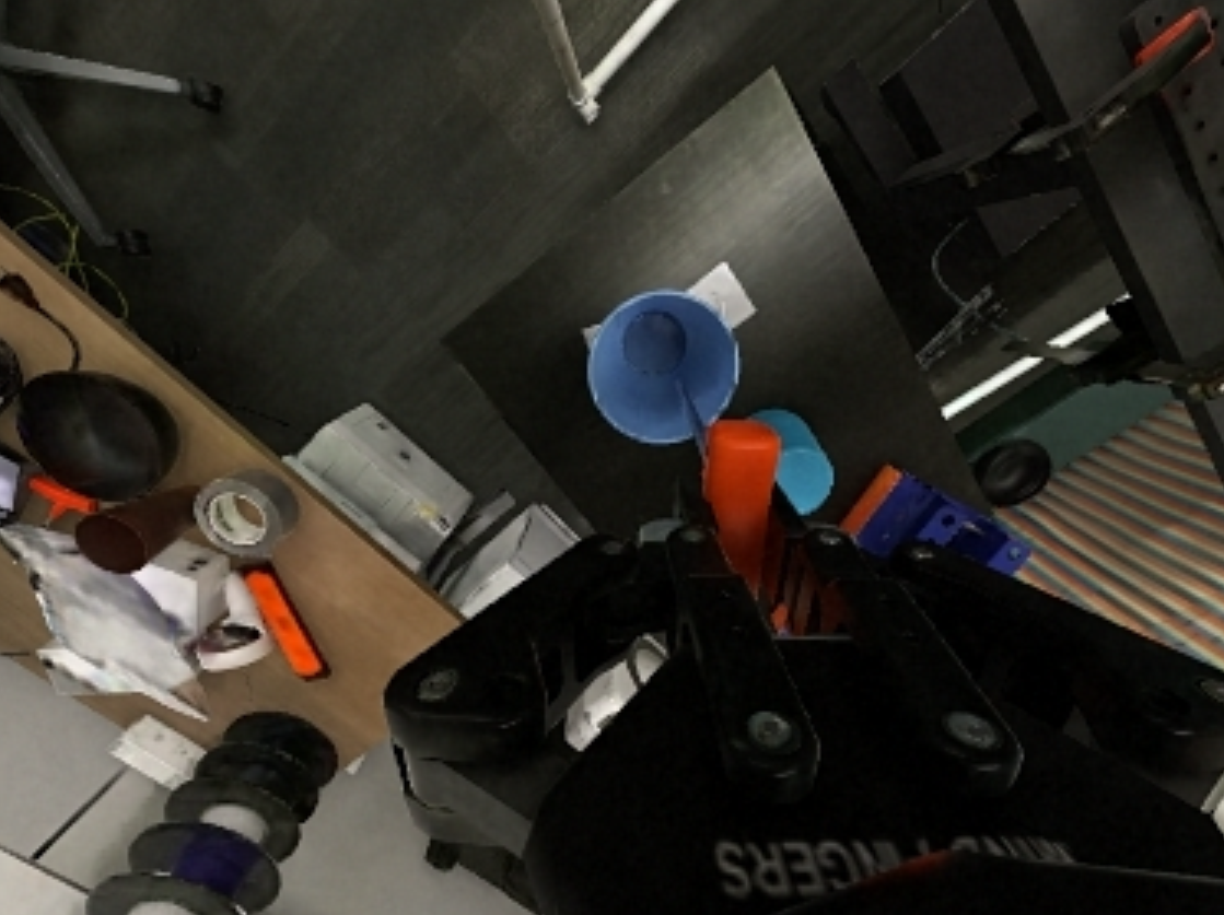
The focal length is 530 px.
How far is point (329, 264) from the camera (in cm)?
130.6
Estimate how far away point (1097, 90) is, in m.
0.37
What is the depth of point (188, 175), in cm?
123.1
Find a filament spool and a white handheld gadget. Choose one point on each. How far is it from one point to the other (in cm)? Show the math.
Filament spool: at (247, 808), depth ≈ 81.5 cm
White handheld gadget: at (247, 614), depth ≈ 79.0 cm
Gap in the image plane ≈ 30.2 cm
Depth gap = 81.5 − 79.0 = 2.5 cm
Distance = √(gap in the image plane² + depth gap²) = √(30.2² + 2.5²) = 30.3 cm
